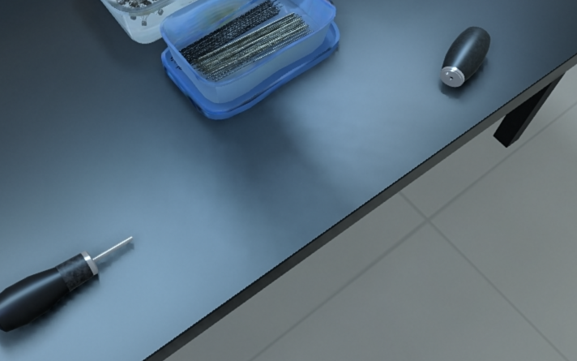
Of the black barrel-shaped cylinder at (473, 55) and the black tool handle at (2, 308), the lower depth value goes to the black tool handle.
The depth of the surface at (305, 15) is 47.5 cm.
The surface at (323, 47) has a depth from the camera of 46.3 cm.
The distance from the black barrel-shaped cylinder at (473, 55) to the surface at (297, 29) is 13.4 cm.
